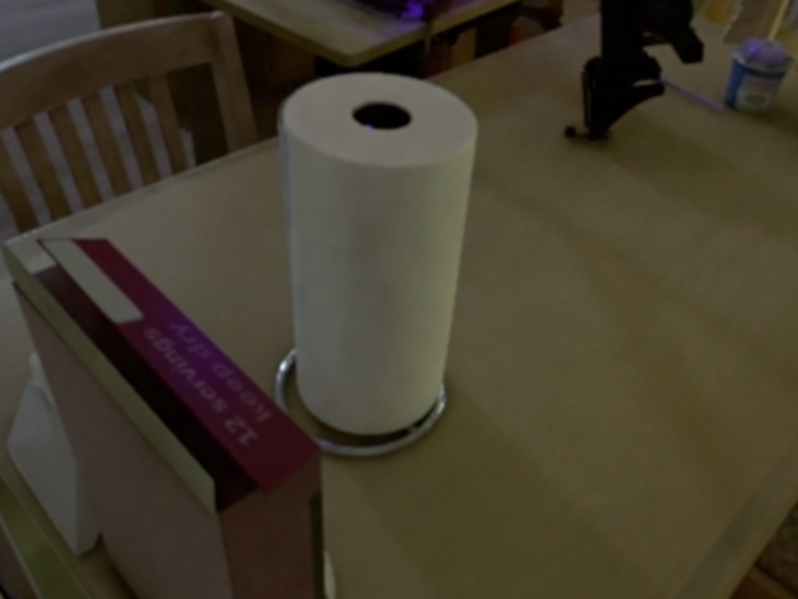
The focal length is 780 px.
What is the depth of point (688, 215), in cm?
99.7
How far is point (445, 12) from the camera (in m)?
1.291
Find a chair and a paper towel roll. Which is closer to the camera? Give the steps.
Chair: at (188, 40), depth ≈ 107.2 cm
Paper towel roll: at (404, 245), depth ≈ 54.2 cm
Compare the depths: 54.2 < 107.2
Closer to the camera: paper towel roll
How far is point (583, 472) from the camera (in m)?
0.674
